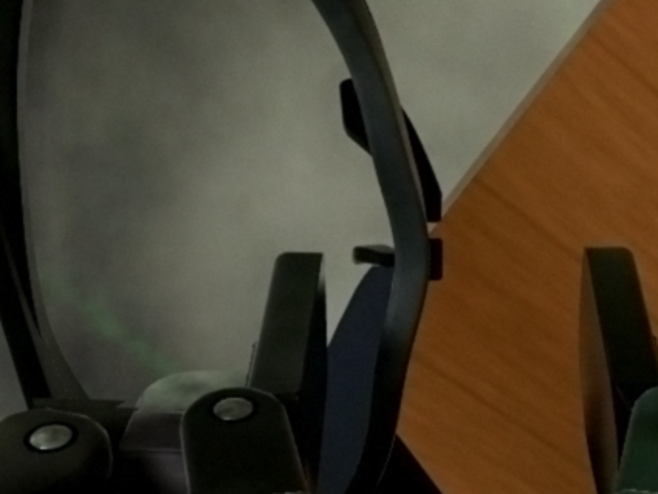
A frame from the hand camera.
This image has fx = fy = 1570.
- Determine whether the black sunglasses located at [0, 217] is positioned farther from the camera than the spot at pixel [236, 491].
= yes
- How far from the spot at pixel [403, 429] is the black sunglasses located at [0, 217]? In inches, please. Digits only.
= 40.2
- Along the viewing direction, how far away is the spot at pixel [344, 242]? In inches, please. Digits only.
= 10.0
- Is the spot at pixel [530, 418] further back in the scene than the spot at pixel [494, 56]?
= yes
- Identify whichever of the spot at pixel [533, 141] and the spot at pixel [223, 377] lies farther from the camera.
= spot at pixel [533, 141]
